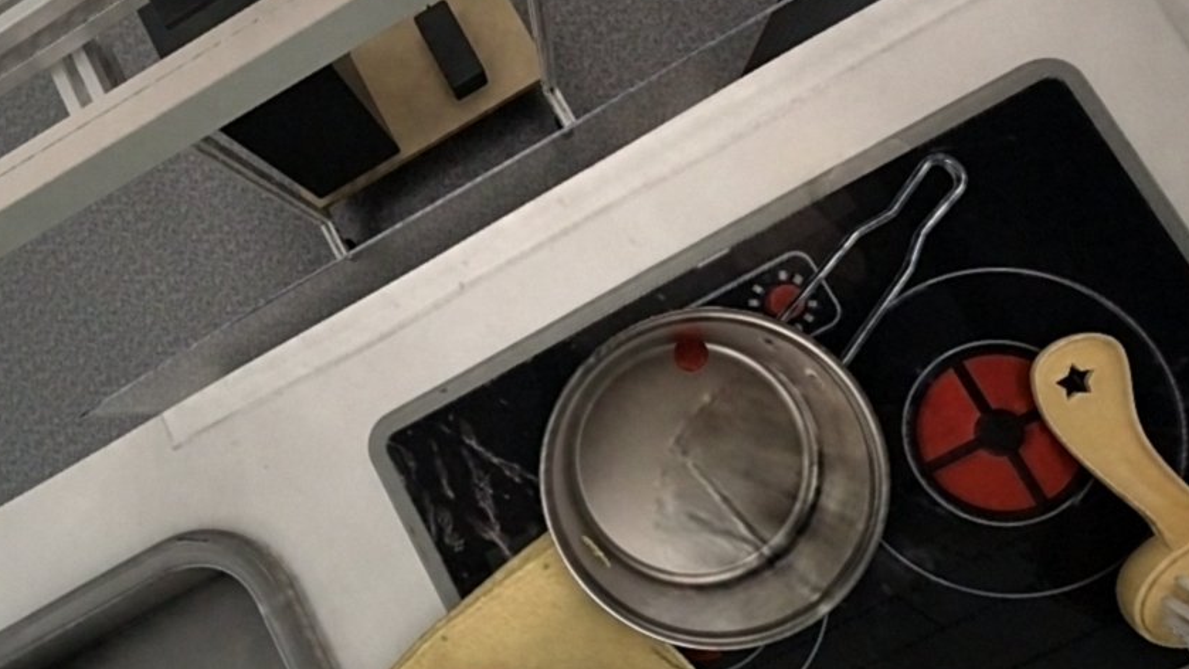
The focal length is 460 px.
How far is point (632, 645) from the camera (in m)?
0.153
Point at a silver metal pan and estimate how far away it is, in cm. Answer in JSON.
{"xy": [795, 461], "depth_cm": 15.5}
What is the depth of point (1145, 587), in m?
0.131
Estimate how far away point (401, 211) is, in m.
0.849
